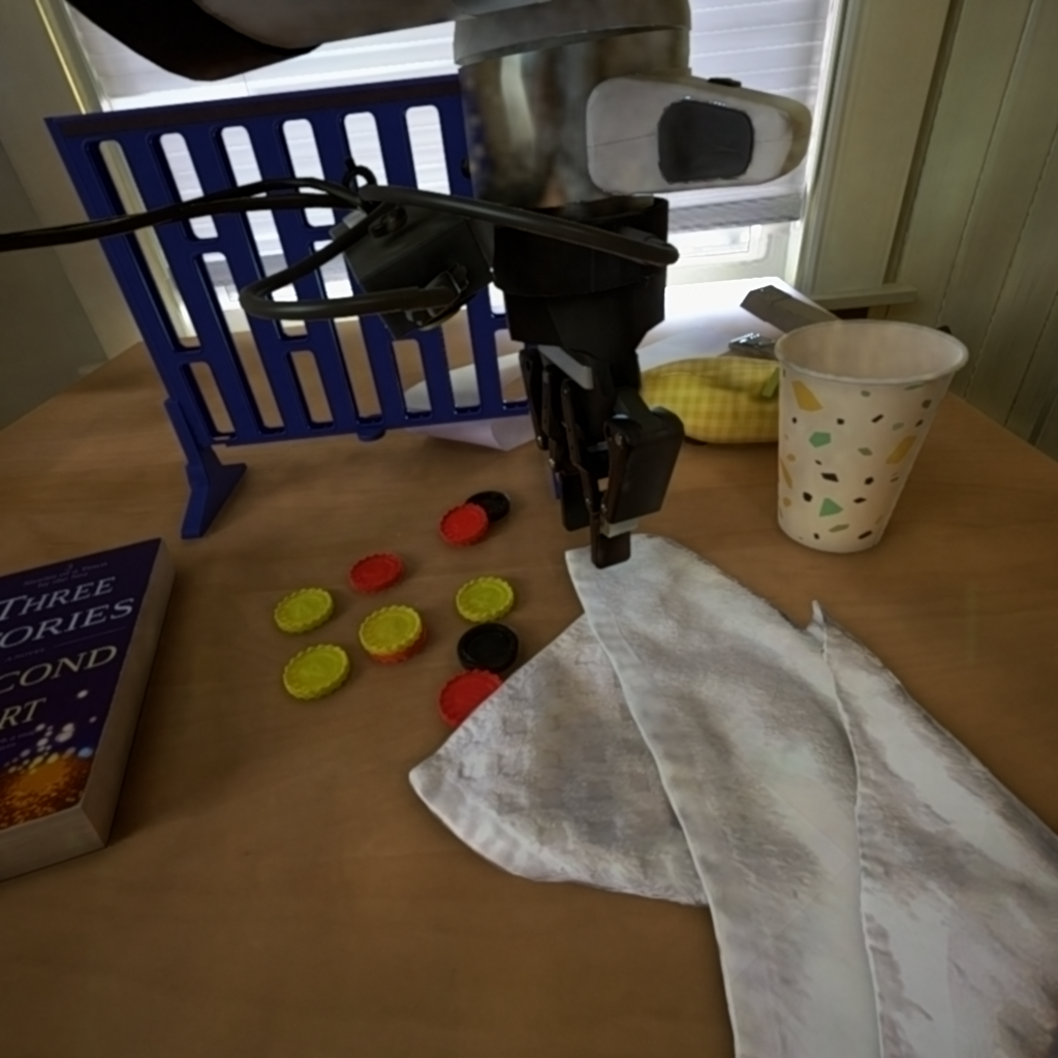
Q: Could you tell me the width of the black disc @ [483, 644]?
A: 1.3 inches
